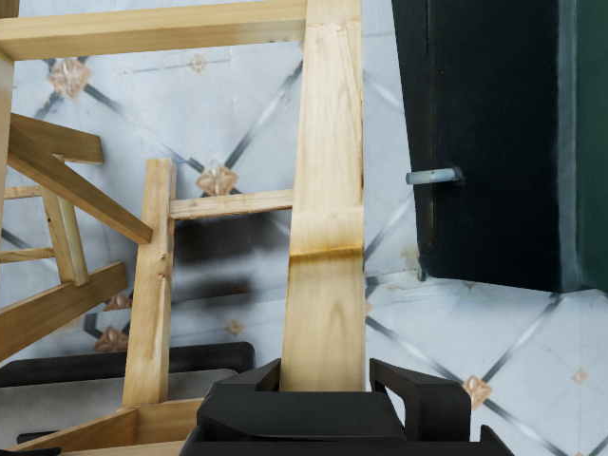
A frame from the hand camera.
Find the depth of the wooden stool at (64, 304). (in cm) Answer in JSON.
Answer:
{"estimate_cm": 48.0}
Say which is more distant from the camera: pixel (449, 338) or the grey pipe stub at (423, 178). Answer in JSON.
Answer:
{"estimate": "pixel (449, 338)"}
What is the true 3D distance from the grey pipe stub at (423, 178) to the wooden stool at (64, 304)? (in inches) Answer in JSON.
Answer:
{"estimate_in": 24.8}
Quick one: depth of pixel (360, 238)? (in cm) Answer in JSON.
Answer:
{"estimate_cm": 18.4}
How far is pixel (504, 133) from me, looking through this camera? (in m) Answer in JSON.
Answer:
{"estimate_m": 0.399}
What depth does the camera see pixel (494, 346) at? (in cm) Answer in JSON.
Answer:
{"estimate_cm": 65.9}
